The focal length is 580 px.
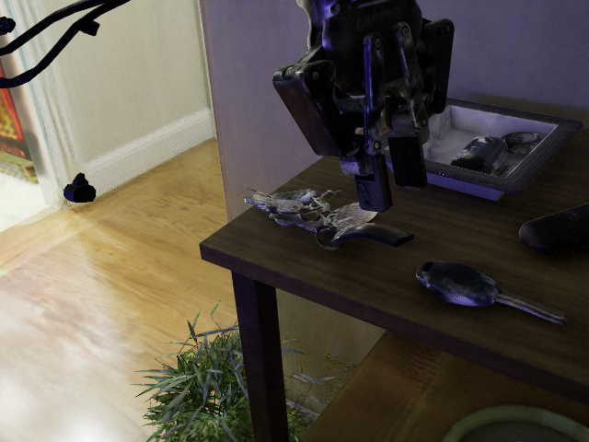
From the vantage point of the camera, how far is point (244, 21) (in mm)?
761

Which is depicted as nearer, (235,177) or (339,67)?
(339,67)

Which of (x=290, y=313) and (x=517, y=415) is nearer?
(x=517, y=415)

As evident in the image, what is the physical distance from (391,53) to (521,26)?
11.77 inches

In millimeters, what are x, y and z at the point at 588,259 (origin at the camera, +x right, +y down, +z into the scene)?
(197, 26, 388)

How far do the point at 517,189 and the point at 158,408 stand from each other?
0.62m

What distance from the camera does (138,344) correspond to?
57.24 inches

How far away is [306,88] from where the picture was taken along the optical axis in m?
0.30

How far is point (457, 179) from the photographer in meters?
0.45

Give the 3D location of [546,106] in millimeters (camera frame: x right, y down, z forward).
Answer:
(257, -117, 591)

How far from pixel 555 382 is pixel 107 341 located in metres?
1.34

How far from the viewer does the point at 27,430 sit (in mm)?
1239

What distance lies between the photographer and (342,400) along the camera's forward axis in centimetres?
72.4

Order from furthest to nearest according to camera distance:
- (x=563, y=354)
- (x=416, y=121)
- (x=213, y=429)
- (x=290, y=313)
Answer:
1. (x=290, y=313)
2. (x=213, y=429)
3. (x=416, y=121)
4. (x=563, y=354)

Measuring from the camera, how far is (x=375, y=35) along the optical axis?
1.053 ft

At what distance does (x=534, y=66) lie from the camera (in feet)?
1.91

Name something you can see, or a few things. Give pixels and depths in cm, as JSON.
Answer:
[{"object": "car key", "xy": [447, 276], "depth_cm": 35.6}, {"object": "small black remote", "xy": [534, 233], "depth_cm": 39.4}]

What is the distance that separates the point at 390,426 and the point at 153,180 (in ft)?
5.81
